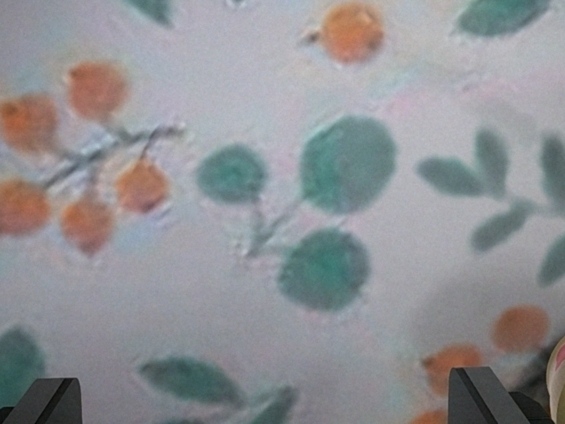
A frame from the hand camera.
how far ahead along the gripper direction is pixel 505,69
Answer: About 0.128m.
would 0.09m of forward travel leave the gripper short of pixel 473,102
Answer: Yes
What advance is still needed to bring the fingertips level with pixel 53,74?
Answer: 0.129m along the approach axis.
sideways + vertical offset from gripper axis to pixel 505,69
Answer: Move 0.081m right and 0.063m up.
